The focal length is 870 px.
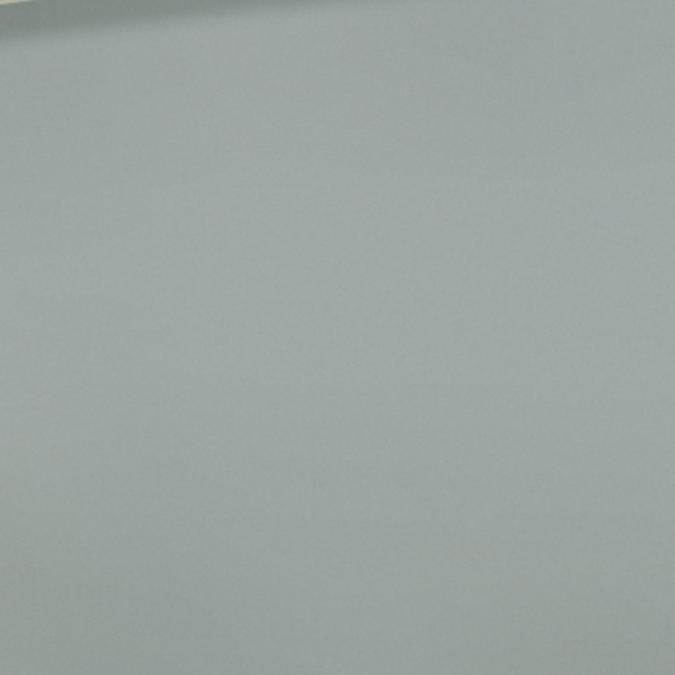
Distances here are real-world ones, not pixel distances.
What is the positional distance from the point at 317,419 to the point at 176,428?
0.039 meters

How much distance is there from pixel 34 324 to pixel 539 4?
0.142 m

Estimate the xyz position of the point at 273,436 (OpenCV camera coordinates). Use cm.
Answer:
(-1.6, 2.5, 21.9)

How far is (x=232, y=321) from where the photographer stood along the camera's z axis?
213 millimetres

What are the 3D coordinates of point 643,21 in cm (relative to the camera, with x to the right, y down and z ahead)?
(5.7, -5.9, 17.6)

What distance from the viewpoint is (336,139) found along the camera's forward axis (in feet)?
0.641

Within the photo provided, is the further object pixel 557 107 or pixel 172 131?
pixel 172 131

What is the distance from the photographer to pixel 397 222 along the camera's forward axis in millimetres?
197

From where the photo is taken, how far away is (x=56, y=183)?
21.4cm

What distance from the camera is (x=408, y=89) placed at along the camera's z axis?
18.9 cm

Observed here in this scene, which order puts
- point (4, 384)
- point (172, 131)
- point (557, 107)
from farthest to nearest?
point (4, 384), point (172, 131), point (557, 107)

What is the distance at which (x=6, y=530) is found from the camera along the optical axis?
0.249m

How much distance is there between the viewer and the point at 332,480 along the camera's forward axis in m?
0.218

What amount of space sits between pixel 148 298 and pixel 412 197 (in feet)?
0.230

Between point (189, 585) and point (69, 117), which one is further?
point (189, 585)

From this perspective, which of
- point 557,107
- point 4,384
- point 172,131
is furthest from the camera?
point 4,384

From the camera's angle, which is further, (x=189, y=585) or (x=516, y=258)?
(x=189, y=585)

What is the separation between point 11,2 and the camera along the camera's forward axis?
0.204m

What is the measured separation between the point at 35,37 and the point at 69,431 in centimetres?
10.0

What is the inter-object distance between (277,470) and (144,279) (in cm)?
5.9

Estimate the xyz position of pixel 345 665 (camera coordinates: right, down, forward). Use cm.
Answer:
(0.2, 8.9, 23.3)

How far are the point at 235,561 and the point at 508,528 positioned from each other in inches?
2.88

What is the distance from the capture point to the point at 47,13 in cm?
20.3
